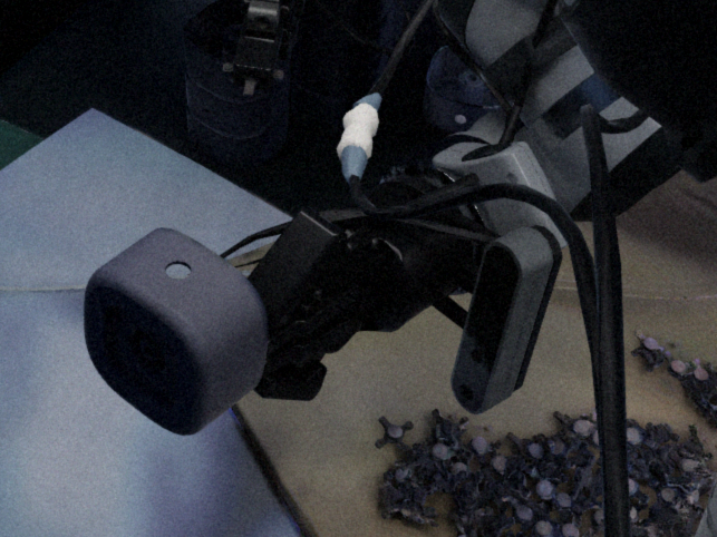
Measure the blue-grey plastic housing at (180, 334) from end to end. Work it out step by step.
True span ≈ 8.8 cm
Endpoints: (117, 256), (235, 403)
Span in the image = sqrt((235 - 117)^2 + (403 - 256)^2) = 189 px
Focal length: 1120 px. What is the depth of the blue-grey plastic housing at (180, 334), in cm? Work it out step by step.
Depth = focal length * true span / span in the image = 1120 * 8.8 / 189 = 52.1 cm
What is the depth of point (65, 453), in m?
0.795
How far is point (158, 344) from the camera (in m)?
0.509
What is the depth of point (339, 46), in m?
0.960
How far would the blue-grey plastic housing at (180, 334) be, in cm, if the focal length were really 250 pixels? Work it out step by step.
Depth = focal length * true span / span in the image = 250 * 8.8 / 189 = 11.6 cm
